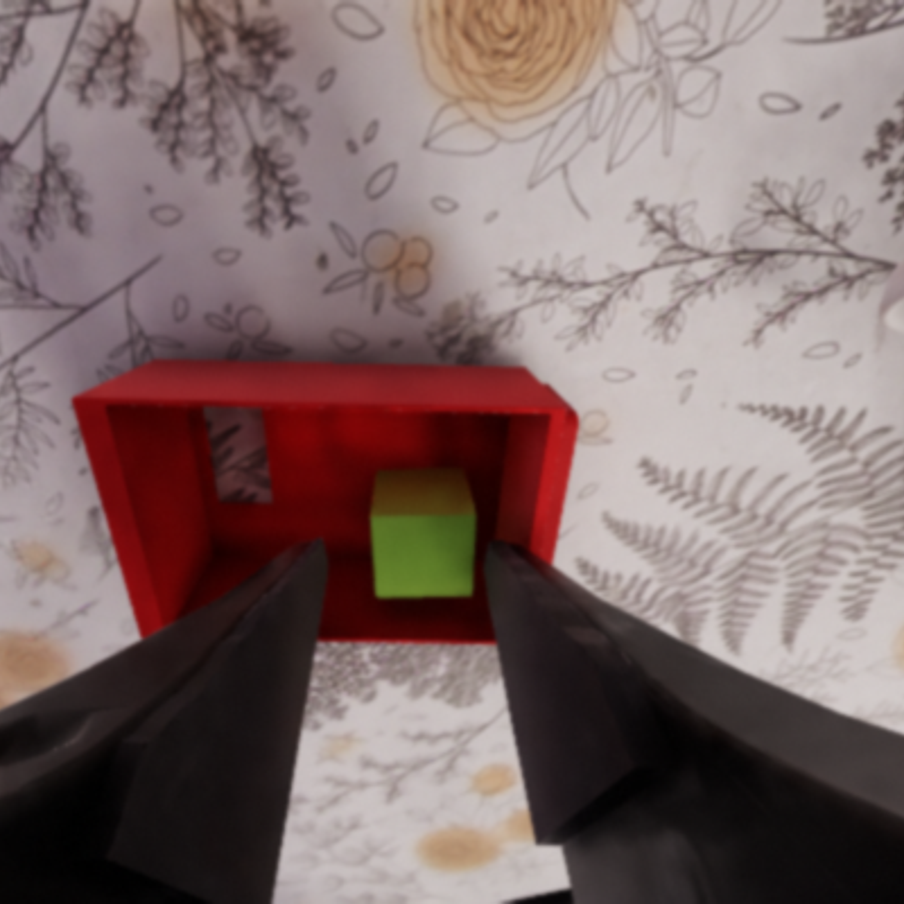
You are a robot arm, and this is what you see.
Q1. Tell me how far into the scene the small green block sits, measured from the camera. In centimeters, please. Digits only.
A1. 10.9

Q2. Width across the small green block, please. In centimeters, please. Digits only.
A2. 2.5

